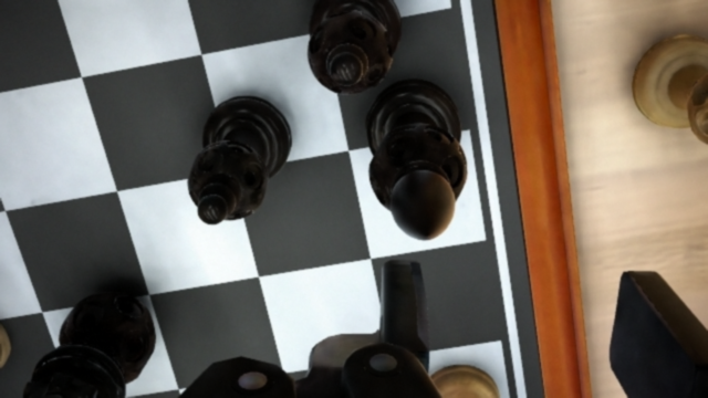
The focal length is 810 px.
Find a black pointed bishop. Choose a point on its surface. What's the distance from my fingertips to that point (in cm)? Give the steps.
Where the fingertips would meet: at (514, 303), depth ≈ 16.5 cm
Black pointed bishop: at (399, 145), depth ≈ 21.2 cm
Forward = object depth − fingertip depth = 21.2 − 16.5 = 4.7 cm
Right of the fingertips ≈ -2.1 cm
Down from the fingertips ≈ -3.5 cm
Straight-line distance = √(forward² + right² + down²) = √(4.7² + (-2.1)² + (-3.5)²) = 6.2 cm
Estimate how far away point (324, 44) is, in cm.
20.3
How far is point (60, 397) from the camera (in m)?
0.23
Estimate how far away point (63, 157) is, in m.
0.27
